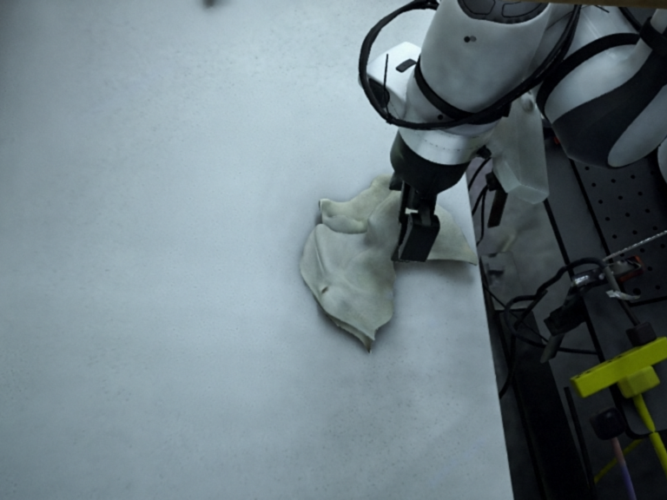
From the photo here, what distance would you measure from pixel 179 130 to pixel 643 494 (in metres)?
1.18

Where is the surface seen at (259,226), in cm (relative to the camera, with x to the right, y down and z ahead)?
(-8.8, -2.7, 105.3)

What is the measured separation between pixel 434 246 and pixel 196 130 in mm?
342

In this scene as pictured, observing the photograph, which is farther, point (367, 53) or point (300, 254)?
point (300, 254)

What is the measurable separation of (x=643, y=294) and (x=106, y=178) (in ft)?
2.16

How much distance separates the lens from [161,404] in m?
0.96

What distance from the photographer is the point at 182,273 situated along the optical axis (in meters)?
1.03

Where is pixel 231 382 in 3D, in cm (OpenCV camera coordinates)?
(-11.1, 14.4, 96.6)

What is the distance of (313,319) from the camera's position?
995mm

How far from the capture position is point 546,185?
81.5 cm

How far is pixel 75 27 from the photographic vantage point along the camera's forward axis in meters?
1.21

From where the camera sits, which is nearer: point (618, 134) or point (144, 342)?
point (618, 134)

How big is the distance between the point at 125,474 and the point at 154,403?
80 mm

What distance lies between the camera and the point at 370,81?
2.647 feet

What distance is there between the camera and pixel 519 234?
6.580 feet

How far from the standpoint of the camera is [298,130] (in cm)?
111.5
